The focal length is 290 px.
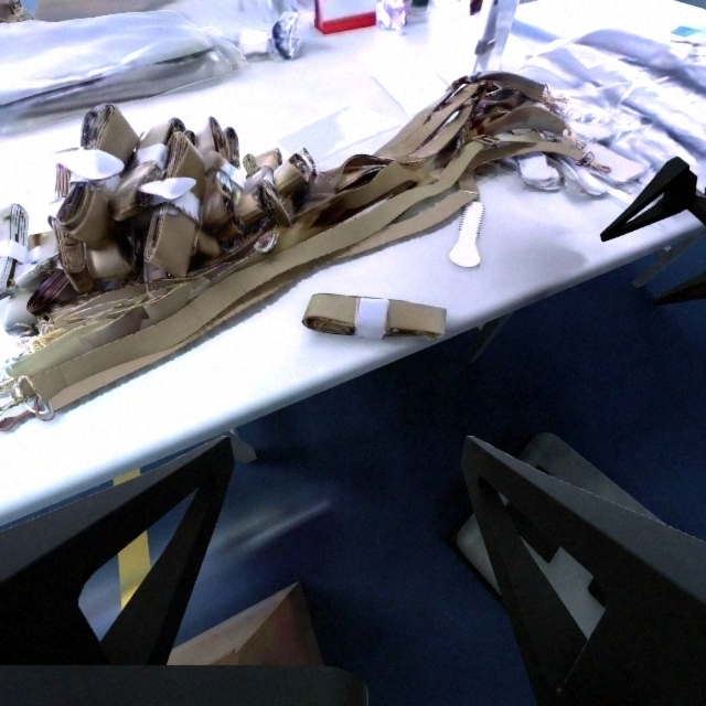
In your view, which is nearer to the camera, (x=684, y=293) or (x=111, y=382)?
(x=684, y=293)

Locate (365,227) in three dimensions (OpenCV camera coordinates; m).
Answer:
(0.022, -0.214, 0.501)

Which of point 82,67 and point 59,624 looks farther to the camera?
point 82,67

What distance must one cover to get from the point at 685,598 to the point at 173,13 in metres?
1.506

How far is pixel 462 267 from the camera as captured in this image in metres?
0.477

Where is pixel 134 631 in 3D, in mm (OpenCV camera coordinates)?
(-55, 70, 74)

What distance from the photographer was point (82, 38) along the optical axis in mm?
775

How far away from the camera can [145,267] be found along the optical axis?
41.2 cm

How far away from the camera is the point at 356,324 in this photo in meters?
0.386

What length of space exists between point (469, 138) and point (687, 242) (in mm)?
1347

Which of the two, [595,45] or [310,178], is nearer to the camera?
[310,178]

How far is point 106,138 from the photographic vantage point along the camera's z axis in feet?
1.203

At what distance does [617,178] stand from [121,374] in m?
0.892

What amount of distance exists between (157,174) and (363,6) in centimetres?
121.3

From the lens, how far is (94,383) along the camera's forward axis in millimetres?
372

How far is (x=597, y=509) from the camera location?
0.197 feet

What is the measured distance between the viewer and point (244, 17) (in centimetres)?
113.8
